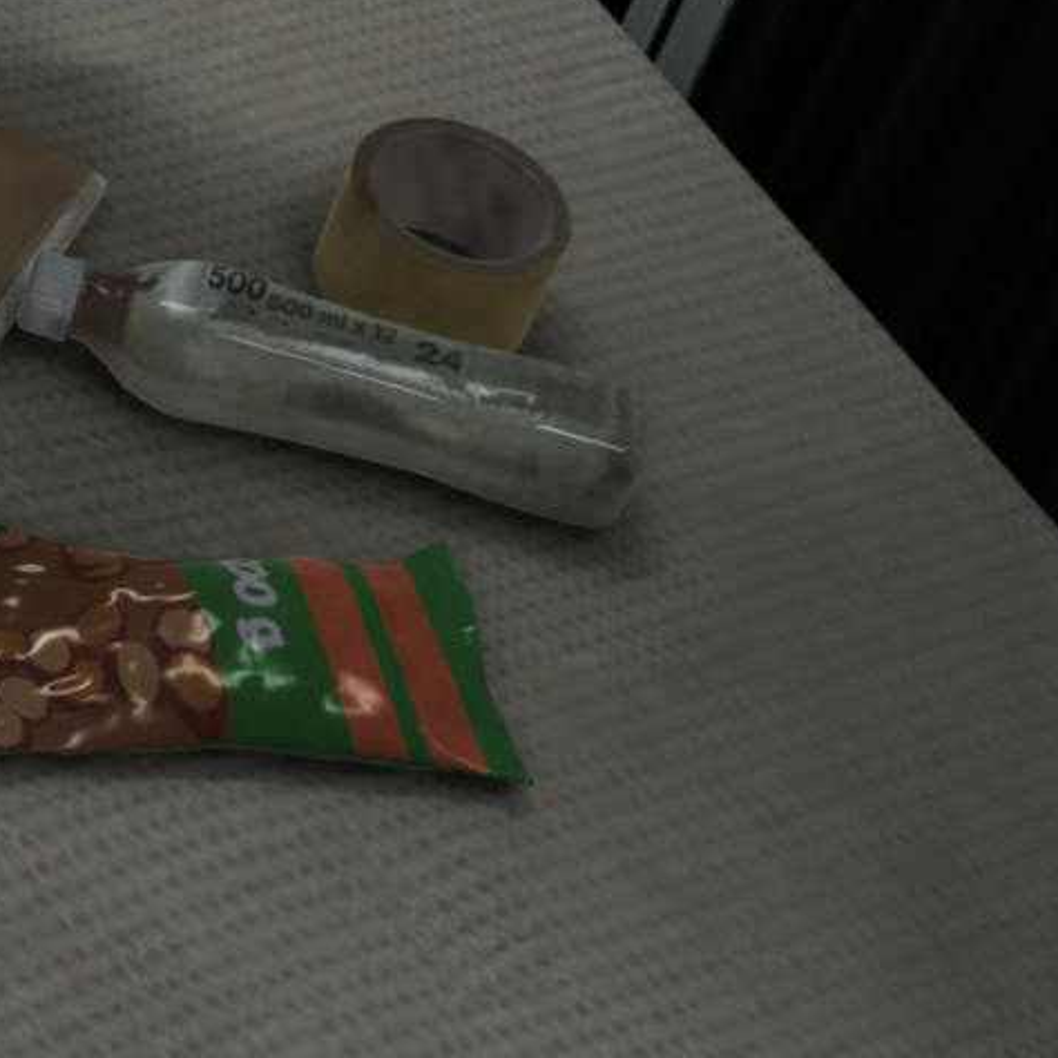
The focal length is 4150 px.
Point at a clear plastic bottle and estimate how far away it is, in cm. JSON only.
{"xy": [574, 422], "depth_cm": 153.1}
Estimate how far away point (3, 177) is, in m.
1.59
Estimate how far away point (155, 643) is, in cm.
141.3
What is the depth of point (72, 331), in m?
1.53
